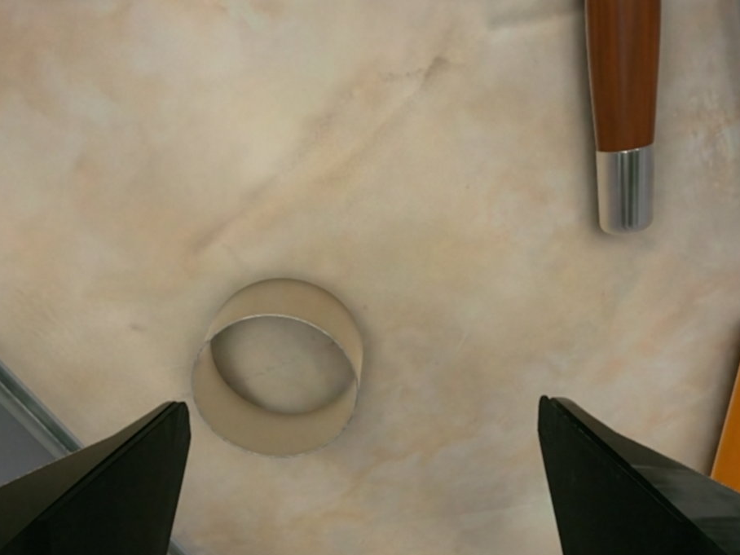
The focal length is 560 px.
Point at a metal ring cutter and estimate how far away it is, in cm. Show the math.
Pixel: (230, 425)
Endpoints: (244, 451), (320, 286)
Size in pixels = sqrt((320 - 244)^2 + (451 - 286)^2) = 182 px
Physical size ≈ 7.7 cm
Distance from the camera = focal length * physical size / size in pixels = 560 * 7.7 / 182 = 23.7 cm
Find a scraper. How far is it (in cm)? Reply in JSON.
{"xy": [619, 92], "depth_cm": 19.2}
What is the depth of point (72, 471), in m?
0.104
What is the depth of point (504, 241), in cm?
23.3
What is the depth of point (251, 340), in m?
0.252
